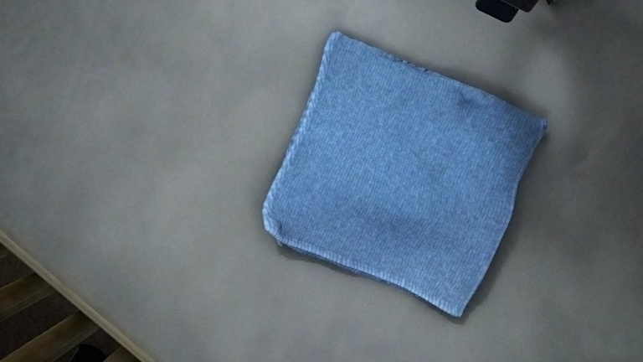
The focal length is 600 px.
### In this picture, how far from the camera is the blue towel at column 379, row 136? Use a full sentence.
The blue towel at column 379, row 136 sits 40 cm from the camera.

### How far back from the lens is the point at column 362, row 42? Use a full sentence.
The estimated depth of the point at column 362, row 42 from the camera is 41 cm.

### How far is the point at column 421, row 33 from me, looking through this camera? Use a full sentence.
Seen from the camera, the point at column 421, row 33 lies at a depth of 41 cm.

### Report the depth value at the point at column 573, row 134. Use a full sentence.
The camera sees the point at column 573, row 134 at a depth of 40 cm.

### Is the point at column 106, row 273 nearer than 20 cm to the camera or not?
No.

